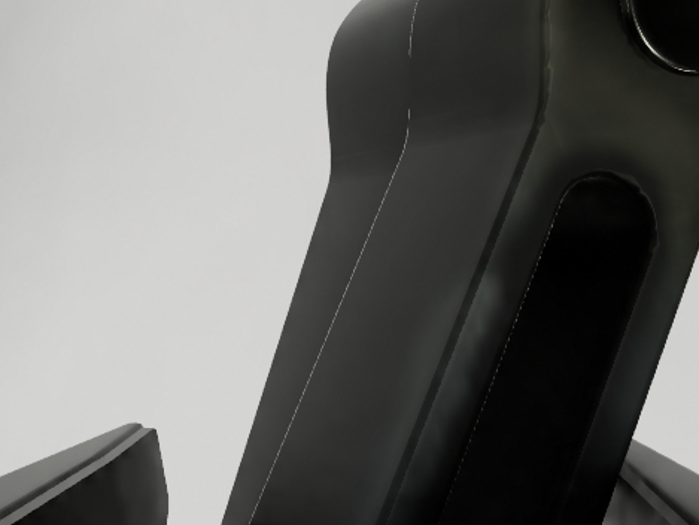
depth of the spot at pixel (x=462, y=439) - 10.4 cm
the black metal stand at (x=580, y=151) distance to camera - 10.8 cm
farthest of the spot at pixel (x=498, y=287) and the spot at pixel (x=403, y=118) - The spot at pixel (x=403, y=118)
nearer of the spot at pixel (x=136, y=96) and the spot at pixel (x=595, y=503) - The spot at pixel (x=595, y=503)
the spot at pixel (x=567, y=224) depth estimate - 12.2 cm
